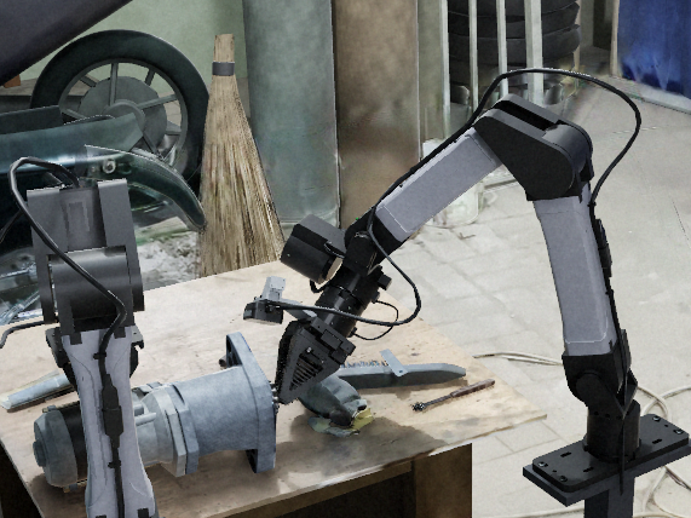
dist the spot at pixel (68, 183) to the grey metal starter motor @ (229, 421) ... 5.3 feet.
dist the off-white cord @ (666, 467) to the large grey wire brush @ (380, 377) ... 2.8 feet.
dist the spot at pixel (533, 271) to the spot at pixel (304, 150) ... 2.2 feet.
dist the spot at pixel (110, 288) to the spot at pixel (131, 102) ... 7.1 feet.
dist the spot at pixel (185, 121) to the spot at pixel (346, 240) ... 5.9 feet.
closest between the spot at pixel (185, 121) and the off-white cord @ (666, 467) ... The off-white cord @ (666, 467).
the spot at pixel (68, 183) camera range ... 9.6 feet.
